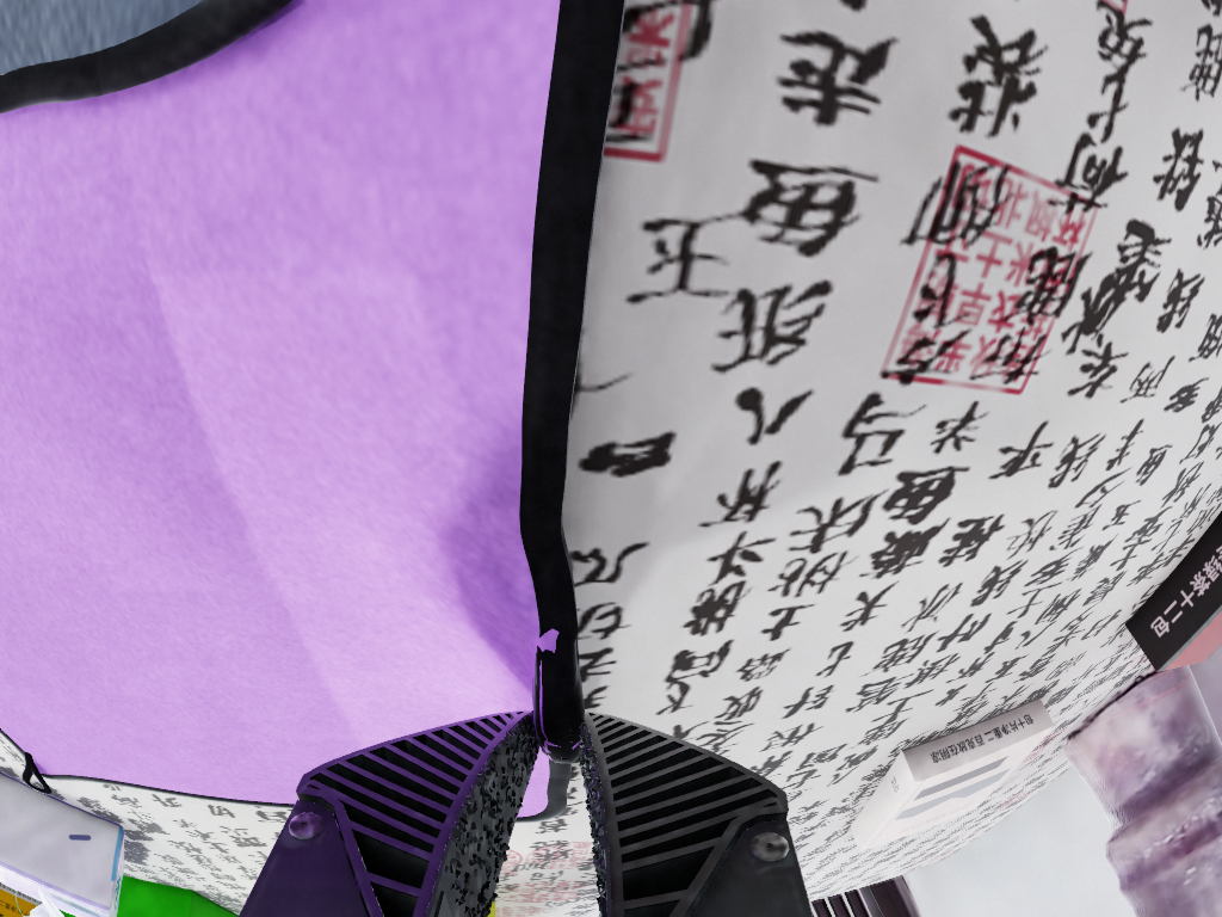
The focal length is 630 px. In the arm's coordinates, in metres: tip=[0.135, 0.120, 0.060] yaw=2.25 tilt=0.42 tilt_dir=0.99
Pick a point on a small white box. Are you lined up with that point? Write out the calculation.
Small white box: pixel (1001, 744)
Where the gripper would land: (545, 570)
Error right in the picture ≈ 0.219 m
Error up in the picture ≈ -0.165 m
Picture right, in the arm's axes = (cos(yaw), sin(yaw)) = (cos(2.25), sin(2.25)) = (-0.628, 0.778)
Picture up, in the arm's axes = (-sin(yaw), cos(yaw)) = (-0.778, -0.628)
Move = error right * picture right + error up * picture up = 0.219 * (-0.628, 0.778) + (-0.165) * (-0.778, -0.628) = (-0.009, 0.274) m
Target = tip + move = (0.135, 0.120) + (-0.009, 0.274) = (0.126, 0.394) m
Length of the move = sqrt((-0.009)^2 + 0.274^2) = 0.274 m
Lined up (within 0.02 m)? 0.274 >= 0.02, so no
